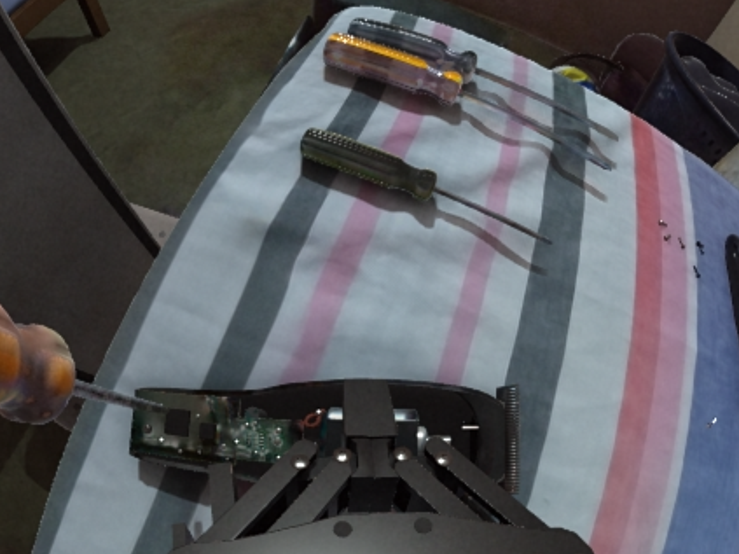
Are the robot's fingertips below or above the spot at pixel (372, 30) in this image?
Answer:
Below
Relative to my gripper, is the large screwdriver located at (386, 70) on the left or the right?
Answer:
Right
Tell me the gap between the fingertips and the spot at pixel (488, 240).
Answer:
0.110 meters
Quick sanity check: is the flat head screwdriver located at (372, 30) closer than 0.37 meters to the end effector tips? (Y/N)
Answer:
Y
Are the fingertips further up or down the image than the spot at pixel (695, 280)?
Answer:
Down
